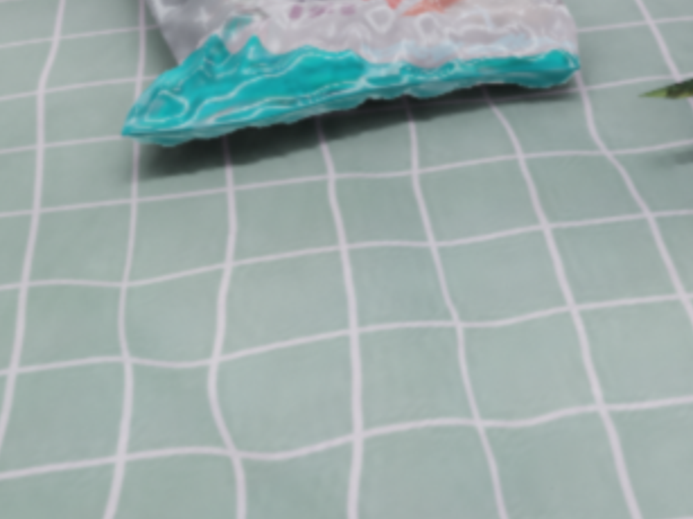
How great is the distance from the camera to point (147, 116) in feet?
2.043

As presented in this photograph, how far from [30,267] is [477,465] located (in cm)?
20.1

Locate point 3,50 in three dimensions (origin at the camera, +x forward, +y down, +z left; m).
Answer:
(0.728, -0.101, 0.166)

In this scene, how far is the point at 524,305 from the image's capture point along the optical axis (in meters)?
0.550

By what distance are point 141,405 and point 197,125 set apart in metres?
0.145

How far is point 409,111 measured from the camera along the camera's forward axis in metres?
0.659

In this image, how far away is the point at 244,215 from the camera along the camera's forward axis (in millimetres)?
606

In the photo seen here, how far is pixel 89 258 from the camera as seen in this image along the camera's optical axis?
1.935ft

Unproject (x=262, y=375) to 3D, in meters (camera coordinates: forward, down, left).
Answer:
(0.529, 0.040, 0.029)

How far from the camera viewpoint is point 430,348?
53.5cm

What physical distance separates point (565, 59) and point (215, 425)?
23.9cm

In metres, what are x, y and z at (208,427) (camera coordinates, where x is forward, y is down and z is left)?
(0.511, 0.056, 0.046)

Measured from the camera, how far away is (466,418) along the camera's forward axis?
1.662ft

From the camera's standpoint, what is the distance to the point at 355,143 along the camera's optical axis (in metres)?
0.642

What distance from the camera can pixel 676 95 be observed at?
23.50 inches
